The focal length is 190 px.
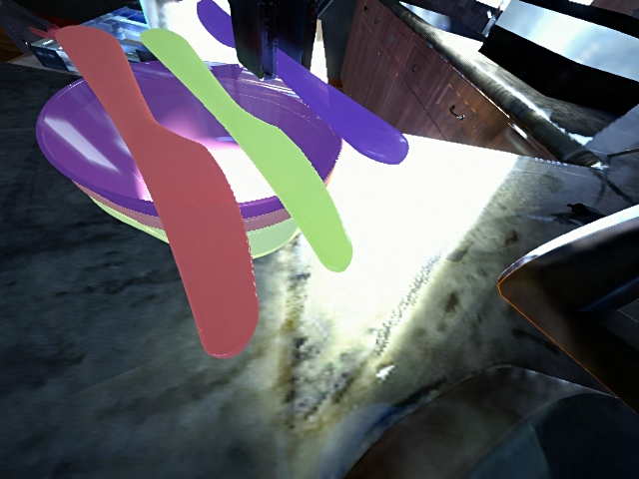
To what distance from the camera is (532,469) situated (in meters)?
0.071

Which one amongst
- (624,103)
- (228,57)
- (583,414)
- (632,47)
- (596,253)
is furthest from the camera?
(624,103)

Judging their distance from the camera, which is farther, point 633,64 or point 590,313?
point 633,64

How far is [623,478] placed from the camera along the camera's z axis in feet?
0.246

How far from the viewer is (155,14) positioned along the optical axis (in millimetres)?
335

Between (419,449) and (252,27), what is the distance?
0.583 ft

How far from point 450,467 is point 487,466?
13 mm

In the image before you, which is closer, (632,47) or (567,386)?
(567,386)

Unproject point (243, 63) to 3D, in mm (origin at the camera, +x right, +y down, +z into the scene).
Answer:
(-34, -80, 88)

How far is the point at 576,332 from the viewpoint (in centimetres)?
6.3

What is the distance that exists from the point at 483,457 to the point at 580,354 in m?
0.050

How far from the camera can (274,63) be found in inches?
3.23

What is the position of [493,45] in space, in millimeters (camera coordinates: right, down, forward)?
(620, -692, 694)

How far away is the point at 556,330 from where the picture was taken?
0.068 metres

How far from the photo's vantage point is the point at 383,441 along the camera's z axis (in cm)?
8.6

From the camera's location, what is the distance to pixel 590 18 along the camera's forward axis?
46.8 centimetres

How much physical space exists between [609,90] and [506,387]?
0.965 meters
